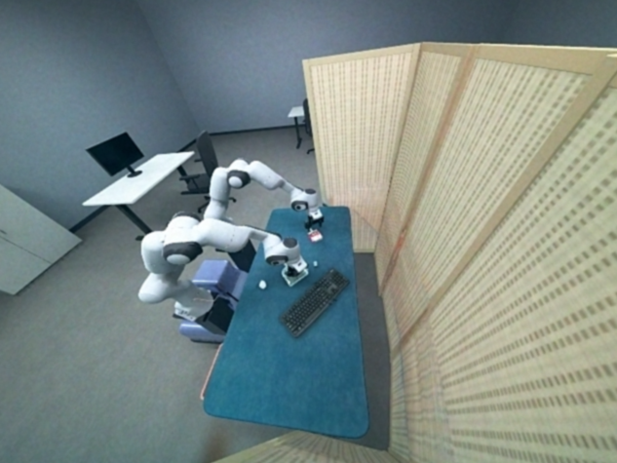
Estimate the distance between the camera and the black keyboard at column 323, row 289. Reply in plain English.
1.089 meters or so.

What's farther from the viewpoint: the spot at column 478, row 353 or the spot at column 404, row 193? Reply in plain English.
It's the spot at column 404, row 193.

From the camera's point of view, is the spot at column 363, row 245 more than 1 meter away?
Yes.

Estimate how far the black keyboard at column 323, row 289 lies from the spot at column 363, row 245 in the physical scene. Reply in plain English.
roughly 1.116 meters

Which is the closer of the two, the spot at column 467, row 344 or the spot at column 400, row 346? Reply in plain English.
Looks like the spot at column 467, row 344.

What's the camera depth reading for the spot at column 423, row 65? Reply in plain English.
About 0.915 meters from the camera.

